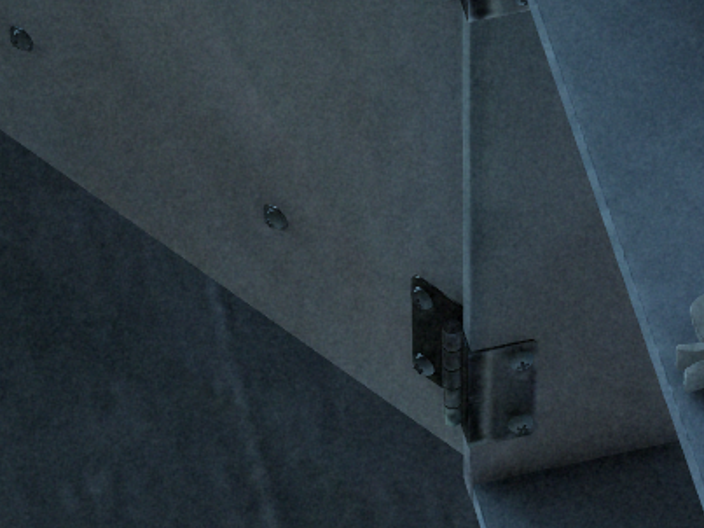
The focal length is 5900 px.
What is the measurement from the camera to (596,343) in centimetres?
164.0

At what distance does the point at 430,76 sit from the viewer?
1.566m

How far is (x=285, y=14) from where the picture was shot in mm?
1599

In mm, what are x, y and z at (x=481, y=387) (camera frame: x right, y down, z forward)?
(36, 34, 1641)

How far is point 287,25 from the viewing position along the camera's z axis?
1.602 meters

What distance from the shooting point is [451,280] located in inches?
64.28

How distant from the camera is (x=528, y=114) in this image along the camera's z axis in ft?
5.078

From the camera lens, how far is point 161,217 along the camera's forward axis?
1733 mm

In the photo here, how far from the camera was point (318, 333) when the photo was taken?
1.711 metres

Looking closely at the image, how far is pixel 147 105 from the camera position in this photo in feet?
5.550
